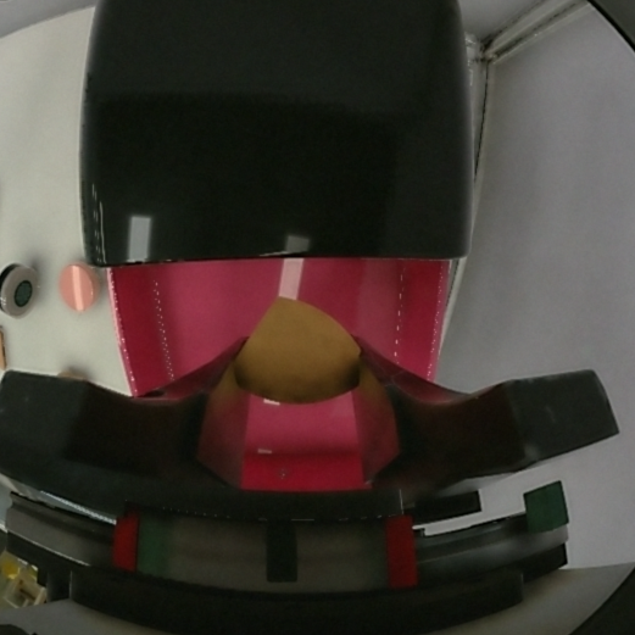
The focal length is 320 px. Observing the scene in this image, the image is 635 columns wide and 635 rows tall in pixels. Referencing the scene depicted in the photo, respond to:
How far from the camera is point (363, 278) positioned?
180 millimetres

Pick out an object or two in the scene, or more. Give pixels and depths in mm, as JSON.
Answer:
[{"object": "round jar", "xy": [22, 295], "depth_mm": 274}]

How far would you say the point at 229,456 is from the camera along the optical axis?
0.325 feet

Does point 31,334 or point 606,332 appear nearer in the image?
point 606,332

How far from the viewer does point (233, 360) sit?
0.365 ft

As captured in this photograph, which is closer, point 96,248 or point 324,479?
point 96,248

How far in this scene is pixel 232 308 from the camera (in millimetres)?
184

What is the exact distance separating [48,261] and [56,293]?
0.04 metres

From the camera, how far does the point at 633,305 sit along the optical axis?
13.3 centimetres

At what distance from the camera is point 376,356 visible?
0.12 meters

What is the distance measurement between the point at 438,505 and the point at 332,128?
12.5cm

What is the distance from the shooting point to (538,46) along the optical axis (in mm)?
194

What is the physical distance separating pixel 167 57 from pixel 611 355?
0.939 feet

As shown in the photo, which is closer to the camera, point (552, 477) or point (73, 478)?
point (73, 478)

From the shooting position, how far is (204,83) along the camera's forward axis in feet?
0.32

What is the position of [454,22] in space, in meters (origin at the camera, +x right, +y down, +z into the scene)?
(0.061, -0.129, 0.091)

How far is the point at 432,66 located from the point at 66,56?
41.9cm

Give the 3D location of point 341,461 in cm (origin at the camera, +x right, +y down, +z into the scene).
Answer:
(1.7, 10.2, 21.4)
